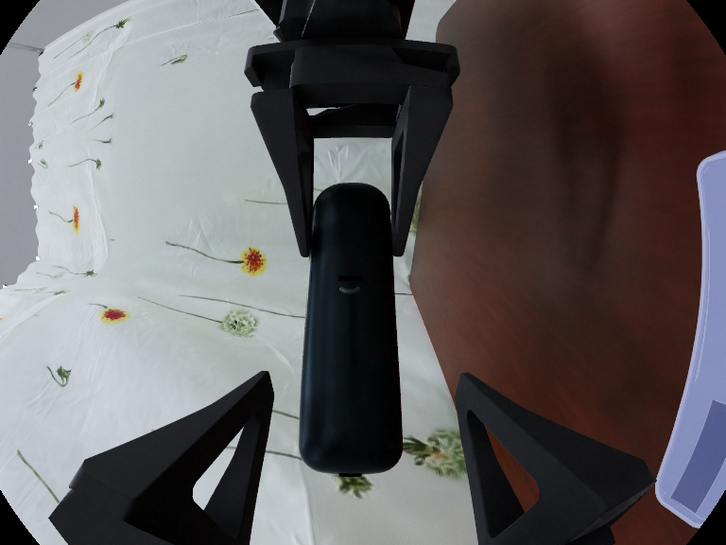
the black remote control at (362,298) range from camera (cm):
12.5
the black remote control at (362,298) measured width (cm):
4.0
